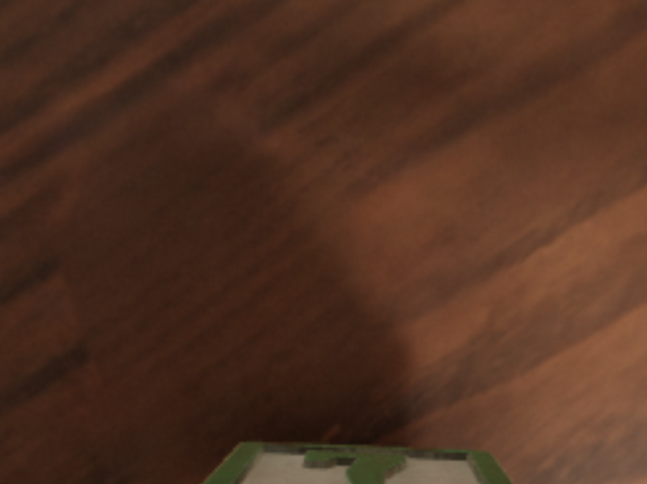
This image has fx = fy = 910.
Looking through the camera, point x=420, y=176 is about 12.3 centimeters away.
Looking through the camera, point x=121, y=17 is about 12.5 centimeters away.
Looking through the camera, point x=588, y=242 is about 12.1 centimeters away.
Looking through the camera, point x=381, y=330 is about 12.2 centimeters away.
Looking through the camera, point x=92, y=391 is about 12.4 centimeters away.
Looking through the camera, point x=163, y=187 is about 12.4 centimeters away.
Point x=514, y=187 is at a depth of 12.2 centimeters.
